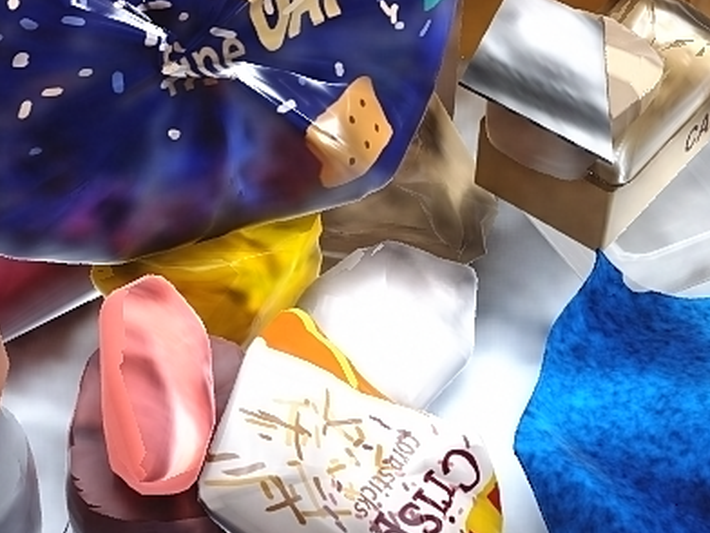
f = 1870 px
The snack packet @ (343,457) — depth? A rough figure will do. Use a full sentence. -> Looking through the camera, the snack packet @ (343,457) is about 0.75 m away.
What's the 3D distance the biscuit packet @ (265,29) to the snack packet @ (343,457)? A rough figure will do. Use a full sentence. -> Between the biscuit packet @ (265,29) and the snack packet @ (343,457), the distance is 0.18 m.
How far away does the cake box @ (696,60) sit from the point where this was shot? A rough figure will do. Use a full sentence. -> The cake box @ (696,60) appears at a camera distance of 0.89 m.
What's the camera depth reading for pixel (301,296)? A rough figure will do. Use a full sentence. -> Pixel (301,296) appears at a camera distance of 0.86 m.
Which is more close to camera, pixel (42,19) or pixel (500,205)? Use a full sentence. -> Looking at pixel (42,19) and pixel (500,205), what sits nearer the lens is pixel (42,19).
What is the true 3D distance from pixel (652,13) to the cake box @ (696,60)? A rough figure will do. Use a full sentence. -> The real-world distance between pixel (652,13) and the cake box @ (696,60) is approximately 0.04 m.
